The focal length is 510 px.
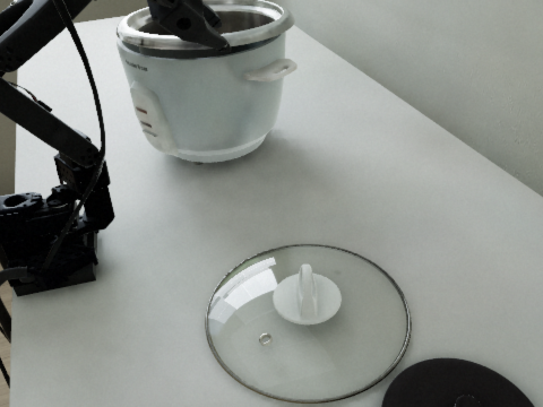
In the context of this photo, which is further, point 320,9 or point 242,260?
point 320,9

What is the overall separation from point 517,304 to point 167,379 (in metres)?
0.333

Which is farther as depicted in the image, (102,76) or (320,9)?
(320,9)

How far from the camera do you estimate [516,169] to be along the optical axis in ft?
2.357

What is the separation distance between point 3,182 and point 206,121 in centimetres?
142.0

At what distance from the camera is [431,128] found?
77.8 centimetres

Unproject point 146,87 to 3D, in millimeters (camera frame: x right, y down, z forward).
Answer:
(-152, -141, 628)

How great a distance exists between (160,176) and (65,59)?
550 millimetres

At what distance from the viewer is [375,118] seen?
2.669ft

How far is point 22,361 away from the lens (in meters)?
0.467

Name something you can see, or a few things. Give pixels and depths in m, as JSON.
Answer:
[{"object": "white rice cooker", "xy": [195, 95], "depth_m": 0.613}, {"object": "glass lid", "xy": [343, 293], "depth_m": 0.488}]

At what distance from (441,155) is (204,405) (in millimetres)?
475

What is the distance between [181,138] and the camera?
0.662 m

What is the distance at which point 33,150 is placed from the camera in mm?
778

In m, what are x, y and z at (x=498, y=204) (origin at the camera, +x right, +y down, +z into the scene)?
(0.275, 0.001, 0.619)

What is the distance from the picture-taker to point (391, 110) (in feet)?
2.733

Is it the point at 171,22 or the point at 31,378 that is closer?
the point at 31,378

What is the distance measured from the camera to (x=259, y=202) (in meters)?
0.644
